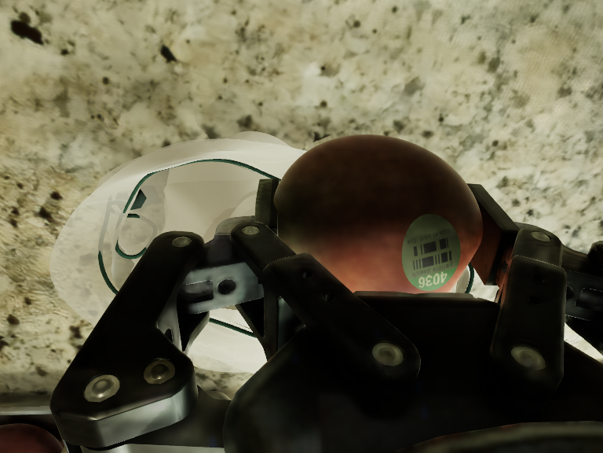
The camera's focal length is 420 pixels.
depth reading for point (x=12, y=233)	30 centimeters
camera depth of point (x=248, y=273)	12 centimeters
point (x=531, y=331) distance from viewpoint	8 centimeters
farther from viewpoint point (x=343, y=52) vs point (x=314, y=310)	point (x=343, y=52)
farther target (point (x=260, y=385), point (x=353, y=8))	point (x=353, y=8)
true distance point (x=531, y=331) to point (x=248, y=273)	7 centimeters
